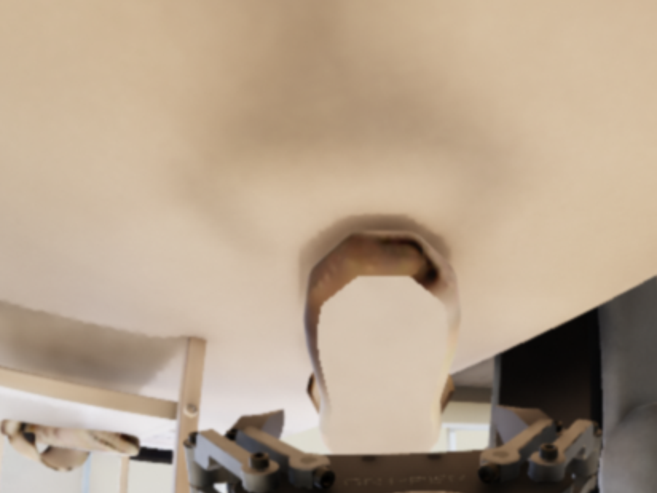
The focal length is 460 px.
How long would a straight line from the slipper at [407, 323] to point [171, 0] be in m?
0.183
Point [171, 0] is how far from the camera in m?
0.117
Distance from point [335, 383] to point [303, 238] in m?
0.110
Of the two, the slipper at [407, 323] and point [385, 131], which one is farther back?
slipper at [407, 323]
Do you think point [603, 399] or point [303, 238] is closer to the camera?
point [303, 238]
